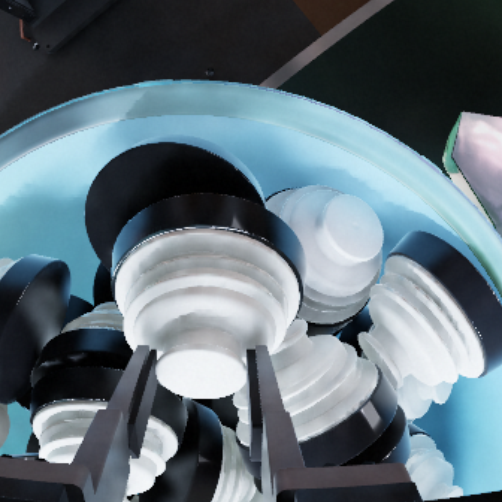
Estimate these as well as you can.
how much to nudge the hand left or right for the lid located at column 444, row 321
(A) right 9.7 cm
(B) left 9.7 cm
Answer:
A
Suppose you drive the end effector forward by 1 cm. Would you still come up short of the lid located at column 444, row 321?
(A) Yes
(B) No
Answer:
A
